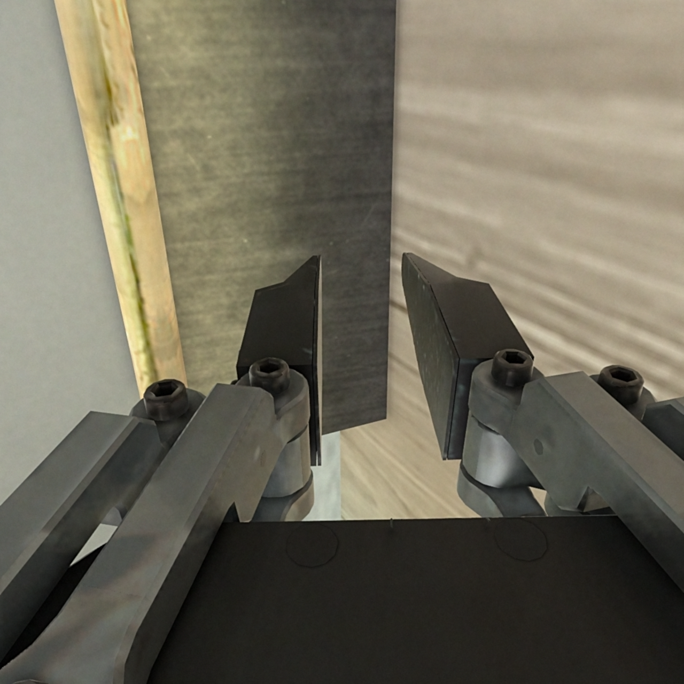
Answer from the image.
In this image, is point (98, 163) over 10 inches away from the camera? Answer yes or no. no
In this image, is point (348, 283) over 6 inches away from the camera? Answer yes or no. yes
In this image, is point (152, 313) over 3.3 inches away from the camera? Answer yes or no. yes
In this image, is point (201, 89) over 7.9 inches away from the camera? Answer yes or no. no
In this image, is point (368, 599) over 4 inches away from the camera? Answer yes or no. no
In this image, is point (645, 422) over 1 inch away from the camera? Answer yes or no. yes
